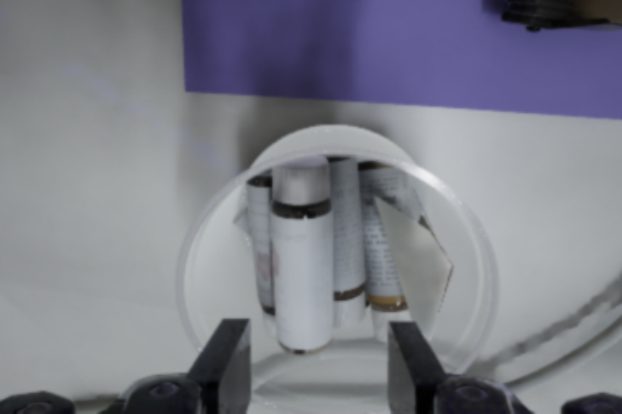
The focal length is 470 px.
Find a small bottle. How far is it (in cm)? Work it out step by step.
Pixel: (306, 283)
Opposite edges: (274, 275), (332, 275)
Size in the image = 332 - 274 = 58 px
Real size ≈ 2.3 cm
Distance from the camera = focal length * real size / size in the image = 470 * 2.3 / 58 = 18.6 cm
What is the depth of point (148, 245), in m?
0.248
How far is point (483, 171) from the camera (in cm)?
22.9
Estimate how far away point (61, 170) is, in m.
0.234
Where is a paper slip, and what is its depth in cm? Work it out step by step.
Pixel: (424, 253)
Opposite edges: (395, 268), (446, 253)
Size in the image = sqrt((446 - 395)^2 + (268 - 253)^2) = 53 px
Real size ≈ 2.2 cm
Distance from the camera = focal length * real size / size in the image = 470 * 2.2 / 53 = 19.5 cm
